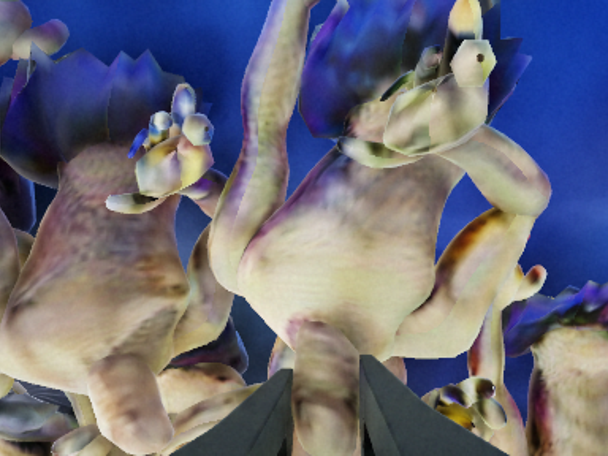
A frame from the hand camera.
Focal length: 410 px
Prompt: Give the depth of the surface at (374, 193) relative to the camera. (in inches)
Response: 3.9 in

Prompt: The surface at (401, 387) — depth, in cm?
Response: 6.6 cm

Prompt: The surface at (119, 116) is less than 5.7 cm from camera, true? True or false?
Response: False

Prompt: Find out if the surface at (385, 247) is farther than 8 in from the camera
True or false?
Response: False

